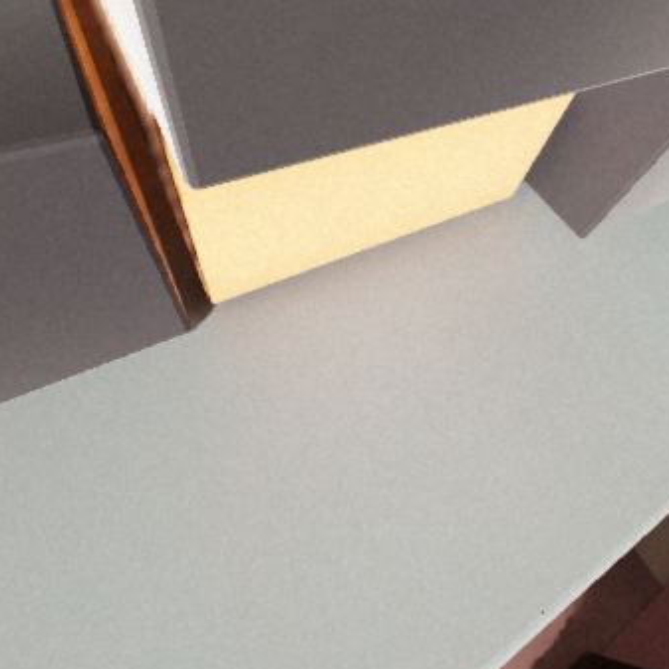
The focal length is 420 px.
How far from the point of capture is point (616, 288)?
136mm

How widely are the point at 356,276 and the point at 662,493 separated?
9.8 centimetres

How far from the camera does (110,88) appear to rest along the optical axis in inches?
6.19

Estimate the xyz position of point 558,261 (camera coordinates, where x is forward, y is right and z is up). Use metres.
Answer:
(0.139, 0.078, 0.026)

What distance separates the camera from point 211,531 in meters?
0.100

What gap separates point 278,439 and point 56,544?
0.047 meters

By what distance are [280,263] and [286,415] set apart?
0.133ft

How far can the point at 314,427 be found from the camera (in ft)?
0.361

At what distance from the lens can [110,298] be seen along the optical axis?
90 mm

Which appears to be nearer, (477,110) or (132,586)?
(477,110)

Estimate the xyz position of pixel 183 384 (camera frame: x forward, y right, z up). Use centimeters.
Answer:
(11.2, -3.7, -1.1)

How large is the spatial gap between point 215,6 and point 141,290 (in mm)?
67

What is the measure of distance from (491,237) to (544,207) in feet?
0.098

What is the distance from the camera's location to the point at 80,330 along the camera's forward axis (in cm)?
9.5

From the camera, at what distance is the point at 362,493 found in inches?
4.13

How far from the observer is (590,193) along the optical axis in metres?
0.132

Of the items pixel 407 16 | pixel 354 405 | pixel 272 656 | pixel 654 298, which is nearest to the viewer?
pixel 407 16

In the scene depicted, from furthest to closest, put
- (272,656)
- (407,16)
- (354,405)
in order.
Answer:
(354,405)
(272,656)
(407,16)

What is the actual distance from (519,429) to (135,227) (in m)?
0.102

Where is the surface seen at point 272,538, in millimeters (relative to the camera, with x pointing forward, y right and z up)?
(100, -12, -42)

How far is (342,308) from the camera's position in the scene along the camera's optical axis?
0.125 metres

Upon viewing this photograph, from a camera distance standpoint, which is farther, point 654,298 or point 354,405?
point 654,298
